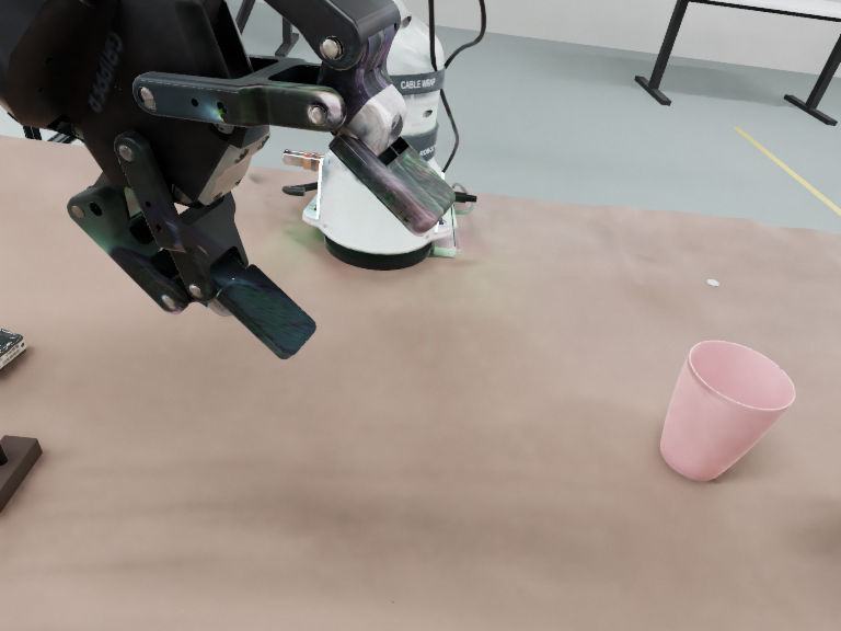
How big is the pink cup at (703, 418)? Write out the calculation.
Actual span ~ 12.1 cm
Edge pixels: (665, 461), (762, 354)
Span in pixels = sqrt((762 - 665)**2 + (461 - 354)**2) = 144 px
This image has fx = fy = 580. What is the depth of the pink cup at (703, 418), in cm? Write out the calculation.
Depth = focal length * actual span / span in pixels = 580 * 12.1 / 144 = 48.7 cm
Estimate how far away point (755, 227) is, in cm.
92.6
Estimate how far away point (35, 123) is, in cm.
18.9
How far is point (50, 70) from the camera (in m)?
0.173
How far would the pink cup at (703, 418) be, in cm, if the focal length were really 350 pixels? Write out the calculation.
Depth = focal length * actual span / span in pixels = 350 * 12.1 / 144 = 29.4 cm
